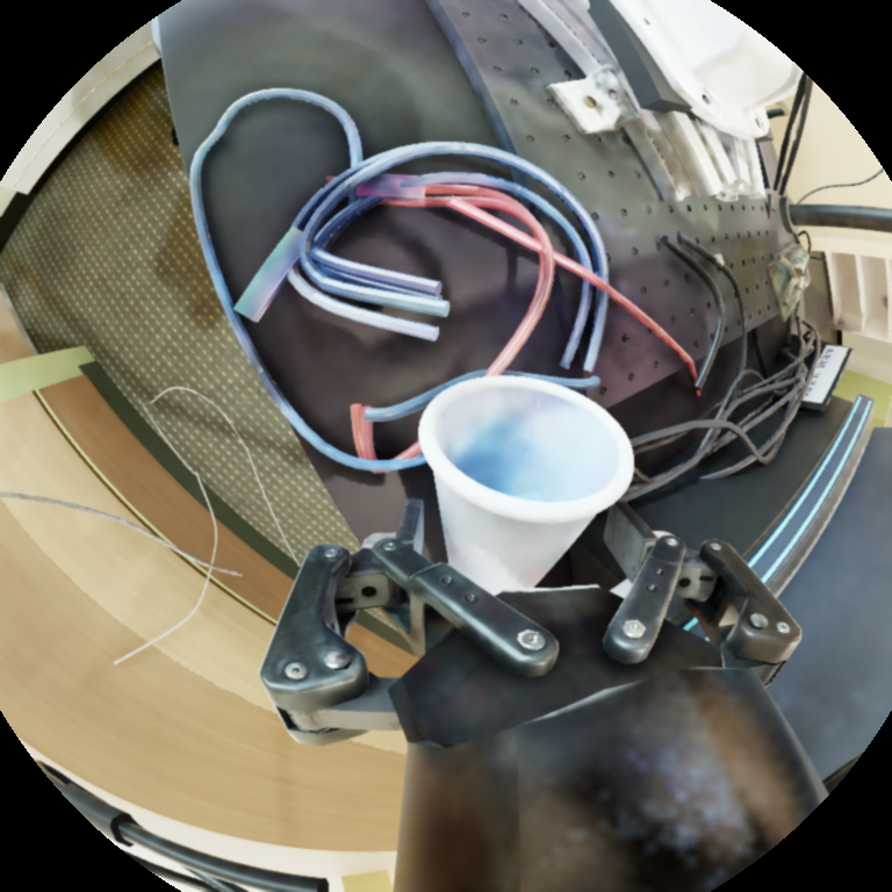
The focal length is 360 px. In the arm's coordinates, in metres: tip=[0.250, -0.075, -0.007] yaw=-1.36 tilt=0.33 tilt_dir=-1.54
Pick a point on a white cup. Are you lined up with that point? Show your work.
White cup: at (563, 439)
Where the gripper would land: (510, 503)
Gap right in the picture ≈ 0.027 m
Gap up in the picture ≈ 0.031 m
Picture right, in the arm's axes = (cos(yaw), sin(yaw)) = (cos(-1.36), sin(-1.36)) = (0.209, -0.978)
Picture up, in the arm's axes = (-sin(yaw), cos(yaw)) = (0.978, 0.209)
Move = gap right × picture right + gap up × picture up = 0.027 × (0.209, -0.978) + 0.031 × (0.978, 0.209) = (0.036, -0.020) m
Target = tip + move = (0.250, -0.075) + (0.036, -0.020) = (0.286, -0.095) m
Distance to move = √(0.036² + (-0.020)²) = 0.041 m
Lined up (within 0.02 m)? 0.041 ≥ 0.02, so no
